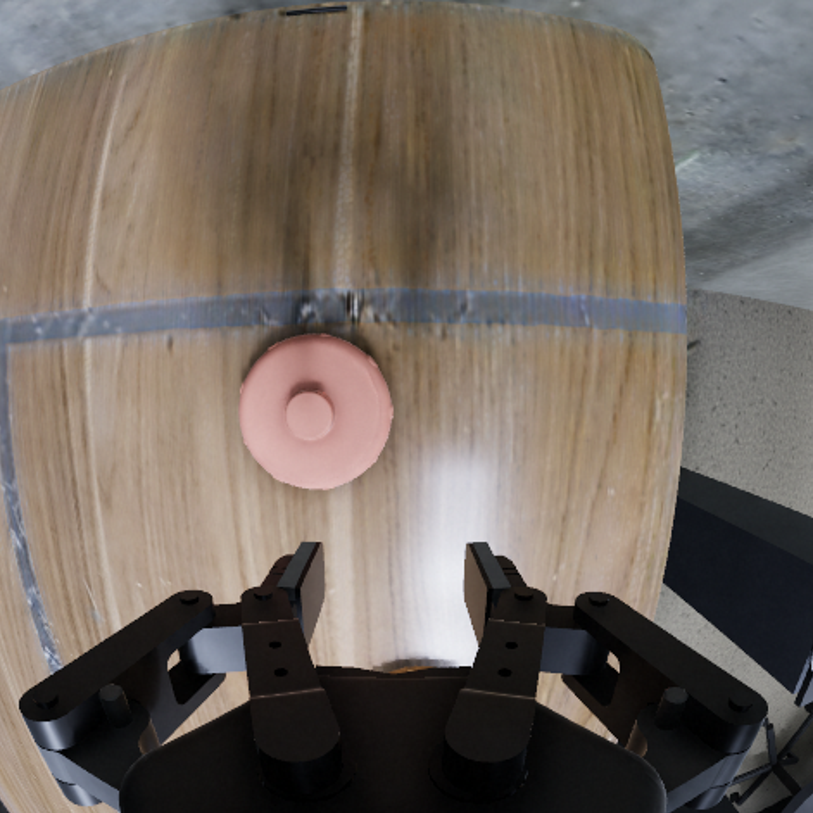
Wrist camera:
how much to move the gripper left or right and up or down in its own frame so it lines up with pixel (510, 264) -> To center pixel (510, 264) on the tool axis, the gripper moves 2.6 inches right and 5.0 inches up.
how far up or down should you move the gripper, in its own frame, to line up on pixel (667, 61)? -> For the arm to point straight at pixel (667, 61), its up/down shift in the gripper's frame is 13.1 inches up.
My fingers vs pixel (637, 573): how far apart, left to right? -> To be in line with pixel (637, 573), the fingertips should slide 6.5 inches right.
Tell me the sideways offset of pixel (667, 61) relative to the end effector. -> The left-right offset of pixel (667, 61) with respect to the end effector is 8.9 inches right.
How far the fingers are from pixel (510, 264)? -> The gap from the gripper tips to pixel (510, 264) is around 7.4 inches.
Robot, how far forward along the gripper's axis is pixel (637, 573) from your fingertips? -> The forward distance from the fingertips along the gripper's axis to pixel (637, 573) is 4.7 inches.
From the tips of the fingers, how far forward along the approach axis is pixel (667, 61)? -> Along where the gripper points, the separation between its tips and pixel (667, 61) is 6.0 inches.
